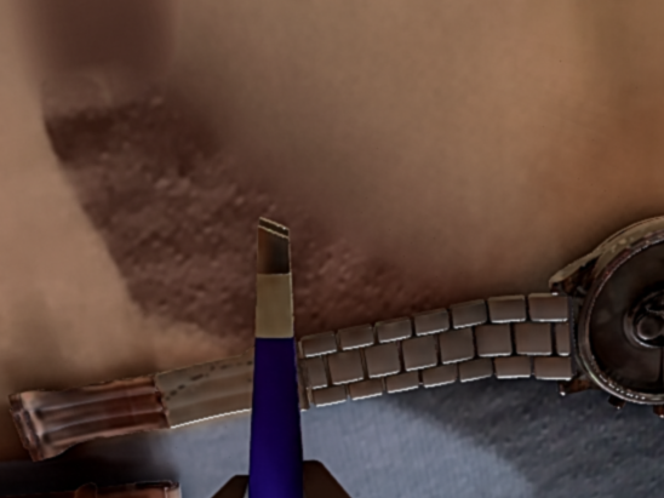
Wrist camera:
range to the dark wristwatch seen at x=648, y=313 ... 14.7 cm
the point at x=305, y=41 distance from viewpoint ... 13.5 cm
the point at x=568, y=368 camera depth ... 14.9 cm
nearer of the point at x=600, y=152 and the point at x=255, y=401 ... the point at x=255, y=401
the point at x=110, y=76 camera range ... 13.3 cm
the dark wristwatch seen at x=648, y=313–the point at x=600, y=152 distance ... 3.8 cm
